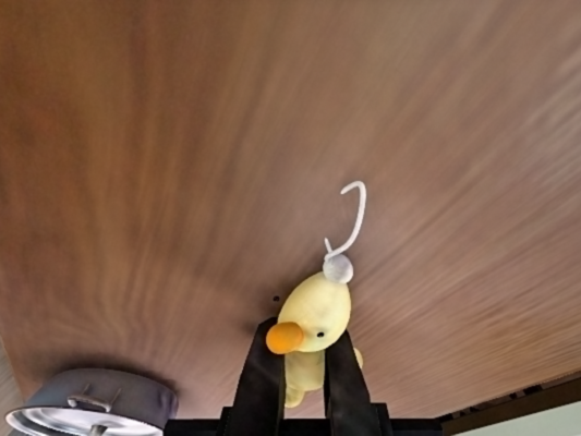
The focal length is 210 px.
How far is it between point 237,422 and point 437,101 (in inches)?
4.62

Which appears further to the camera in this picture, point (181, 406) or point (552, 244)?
point (181, 406)

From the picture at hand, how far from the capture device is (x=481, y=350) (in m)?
0.12

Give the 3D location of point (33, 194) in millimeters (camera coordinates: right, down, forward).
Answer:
(-93, -8, 88)

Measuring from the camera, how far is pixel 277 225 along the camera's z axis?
85mm

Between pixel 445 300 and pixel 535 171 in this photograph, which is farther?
pixel 445 300

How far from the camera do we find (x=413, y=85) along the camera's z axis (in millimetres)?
55

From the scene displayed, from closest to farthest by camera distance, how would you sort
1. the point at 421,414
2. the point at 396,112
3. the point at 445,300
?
the point at 396,112, the point at 445,300, the point at 421,414

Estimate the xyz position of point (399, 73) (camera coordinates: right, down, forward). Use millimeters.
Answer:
(30, -39, 54)

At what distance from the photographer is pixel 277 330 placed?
8.3cm

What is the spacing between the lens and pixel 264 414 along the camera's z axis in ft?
0.24

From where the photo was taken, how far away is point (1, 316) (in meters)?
0.14

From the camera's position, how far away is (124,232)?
0.309 feet

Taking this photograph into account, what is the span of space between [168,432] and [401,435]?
82mm

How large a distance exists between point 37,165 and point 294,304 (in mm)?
103

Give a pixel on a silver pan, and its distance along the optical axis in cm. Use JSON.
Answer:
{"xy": [109, 394], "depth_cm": 15.3}

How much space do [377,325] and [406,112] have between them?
0.364ft

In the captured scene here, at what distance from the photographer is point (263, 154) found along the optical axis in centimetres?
7.0

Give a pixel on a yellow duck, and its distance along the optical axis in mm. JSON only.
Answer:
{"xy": [327, 317], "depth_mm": 82}
